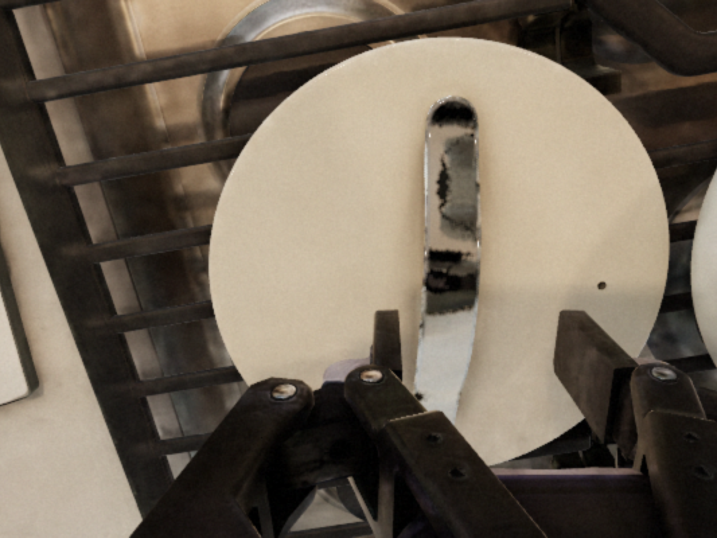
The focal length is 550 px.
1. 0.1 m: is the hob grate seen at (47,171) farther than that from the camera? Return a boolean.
True
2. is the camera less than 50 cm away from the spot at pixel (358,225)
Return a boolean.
True
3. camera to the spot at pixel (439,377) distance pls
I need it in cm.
22.9 cm.
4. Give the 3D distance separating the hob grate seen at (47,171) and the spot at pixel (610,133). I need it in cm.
23.4 cm.
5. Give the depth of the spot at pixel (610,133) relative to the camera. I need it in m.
0.217 m.
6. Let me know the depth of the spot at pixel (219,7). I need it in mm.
272 mm.
